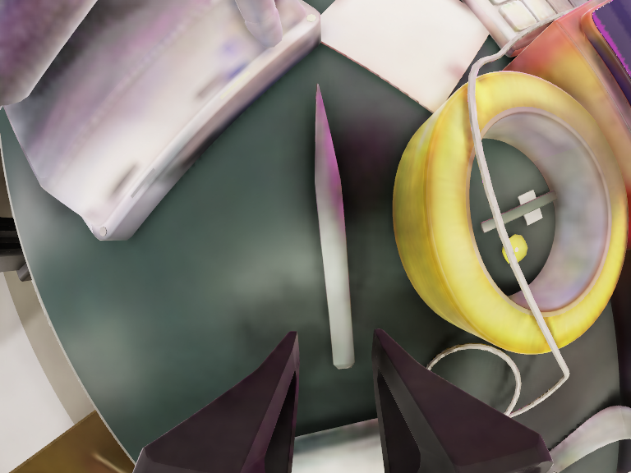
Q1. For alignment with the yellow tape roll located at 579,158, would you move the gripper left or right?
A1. The answer is right.

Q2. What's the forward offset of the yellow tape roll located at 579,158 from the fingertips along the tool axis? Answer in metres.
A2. Around 0.020 metres to go.

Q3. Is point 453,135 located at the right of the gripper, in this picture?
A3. Yes.

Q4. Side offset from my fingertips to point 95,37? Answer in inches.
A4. 3.7 inches to the left to line up with point 95,37.

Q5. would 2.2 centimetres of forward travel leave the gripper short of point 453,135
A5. No.

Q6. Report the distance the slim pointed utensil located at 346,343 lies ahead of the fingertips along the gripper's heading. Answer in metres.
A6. 0.016 metres.

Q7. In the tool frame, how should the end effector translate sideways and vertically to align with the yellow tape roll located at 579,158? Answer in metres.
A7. Aligning the claw with the yellow tape roll located at 579,158 in the gripper's frame takes 0.105 metres to the right and 0.072 metres up.

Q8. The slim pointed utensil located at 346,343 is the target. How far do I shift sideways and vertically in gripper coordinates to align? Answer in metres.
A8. The sideways and vertical offset from the gripper's axis to the slim pointed utensil located at 346,343 is 0.006 metres to the right and 0.015 metres down.

